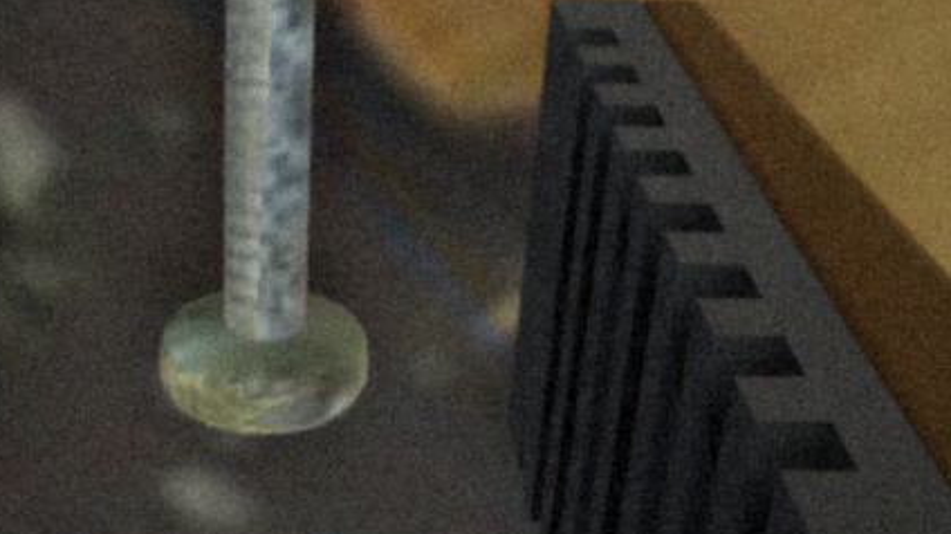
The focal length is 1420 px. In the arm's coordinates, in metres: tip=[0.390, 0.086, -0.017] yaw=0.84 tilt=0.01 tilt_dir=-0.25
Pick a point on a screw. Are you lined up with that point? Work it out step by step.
Screw: pixel (317, 348)
Where the gripper would land: (270, 157)
Gap right in the picture ≈ 0.002 m
Gap up in the picture ≈ -0.011 m
Picture right, in the arm's axes = (cos(yaw), sin(yaw)) = (cos(0.84), sin(0.84)) = (0.667, 0.745)
Picture up, in the arm's axes = (-sin(yaw), cos(yaw)) = (-0.745, 0.667)
Move = gap right · picture right + gap up · picture up = 0.002 · (0.667, 0.745) + (-0.011) · (-0.745, 0.667) = (0.010, -0.006) m
New position = tip + move = (0.390, 0.086) + (0.010, -0.006) = (0.400, 0.080) m
Distance to move = √(0.010² + (-0.006)²) = 0.012 m
Lined up (within 0.02 m)? 0.012 < 0.02, so yes
